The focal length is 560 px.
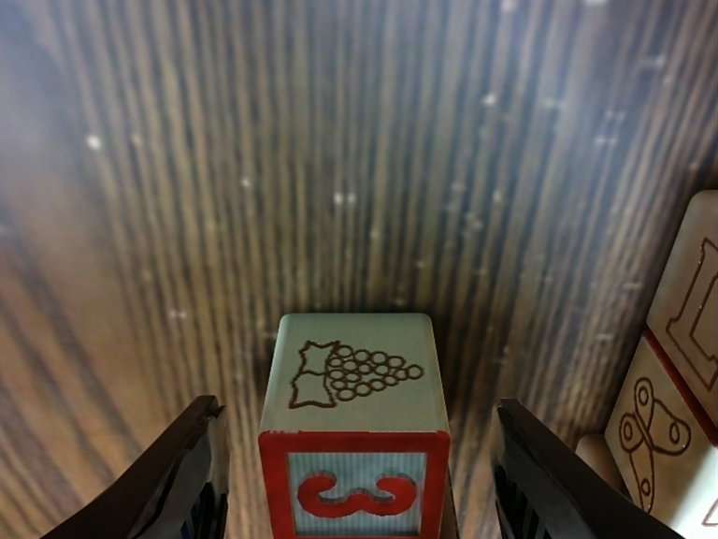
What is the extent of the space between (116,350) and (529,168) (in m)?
0.089

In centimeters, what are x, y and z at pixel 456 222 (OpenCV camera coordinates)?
(1.7, -0.8, 10.0)

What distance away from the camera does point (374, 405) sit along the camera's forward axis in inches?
3.53

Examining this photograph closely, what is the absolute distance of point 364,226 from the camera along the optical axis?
0.331 ft

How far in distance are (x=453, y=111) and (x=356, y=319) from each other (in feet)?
0.139

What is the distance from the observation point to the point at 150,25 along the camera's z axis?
83 mm

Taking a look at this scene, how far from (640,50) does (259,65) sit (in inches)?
2.25

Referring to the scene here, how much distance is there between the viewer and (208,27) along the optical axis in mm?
83

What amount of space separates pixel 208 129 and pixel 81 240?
0.109ft

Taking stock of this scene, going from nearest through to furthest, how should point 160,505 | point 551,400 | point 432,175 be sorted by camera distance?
point 160,505 → point 432,175 → point 551,400

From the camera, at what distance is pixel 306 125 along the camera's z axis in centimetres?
9.1

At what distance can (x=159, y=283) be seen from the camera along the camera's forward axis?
0.353ft

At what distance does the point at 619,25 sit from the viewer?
3.24 inches

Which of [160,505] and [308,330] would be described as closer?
[160,505]

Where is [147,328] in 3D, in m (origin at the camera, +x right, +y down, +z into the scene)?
(-0.043, 0.012, 0.114)

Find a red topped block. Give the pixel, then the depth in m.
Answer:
(340, 444), 0.086 m

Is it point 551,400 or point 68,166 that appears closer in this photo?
point 68,166

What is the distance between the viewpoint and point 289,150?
0.093m
